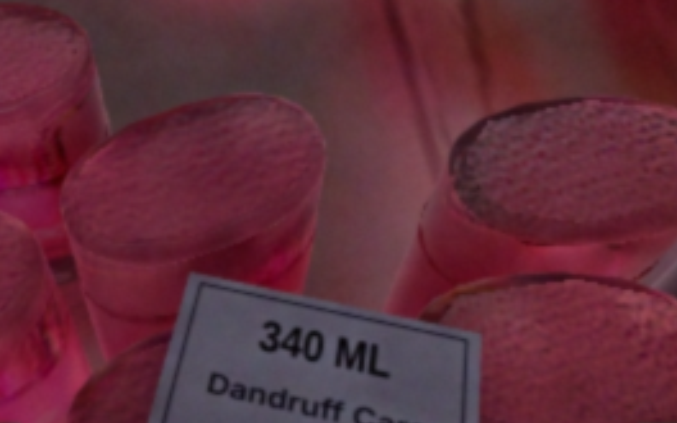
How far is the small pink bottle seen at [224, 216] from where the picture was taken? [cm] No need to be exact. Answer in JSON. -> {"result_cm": 13}
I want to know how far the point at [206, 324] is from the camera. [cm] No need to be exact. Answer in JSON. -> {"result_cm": 12}
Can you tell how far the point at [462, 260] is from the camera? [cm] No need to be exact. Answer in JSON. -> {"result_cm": 15}
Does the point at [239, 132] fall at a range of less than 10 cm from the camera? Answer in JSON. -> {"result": false}
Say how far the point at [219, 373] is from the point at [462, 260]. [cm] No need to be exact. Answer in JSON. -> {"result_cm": 5}
